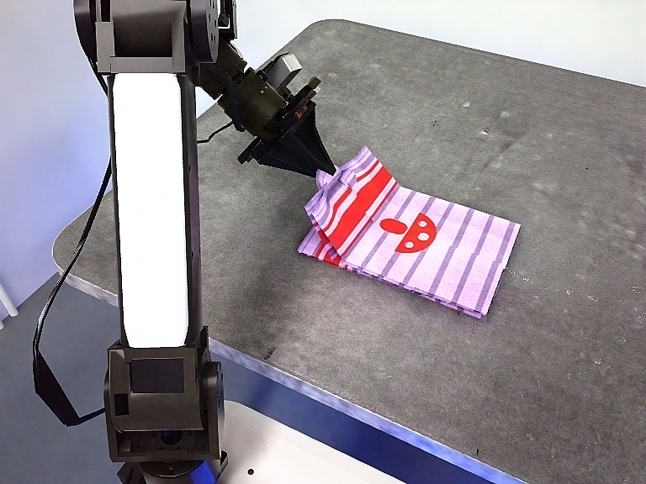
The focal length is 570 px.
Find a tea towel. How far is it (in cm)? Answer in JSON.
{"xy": [392, 242], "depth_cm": 67.9}
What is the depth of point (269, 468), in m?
0.502
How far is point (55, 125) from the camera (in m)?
1.486
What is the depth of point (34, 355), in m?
0.403
